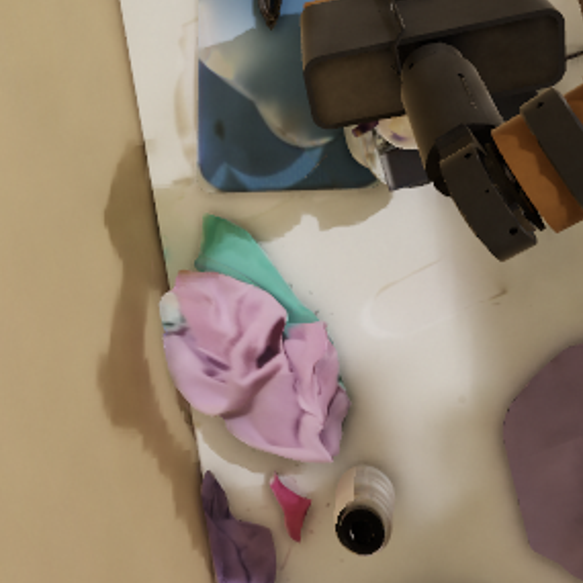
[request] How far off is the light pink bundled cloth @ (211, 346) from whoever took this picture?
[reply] 76.0 centimeters.
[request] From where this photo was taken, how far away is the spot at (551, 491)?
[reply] 76.7 centimeters.
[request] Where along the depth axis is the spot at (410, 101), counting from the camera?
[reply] 42.4 centimeters.
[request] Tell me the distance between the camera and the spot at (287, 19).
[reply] 81.0 centimeters.
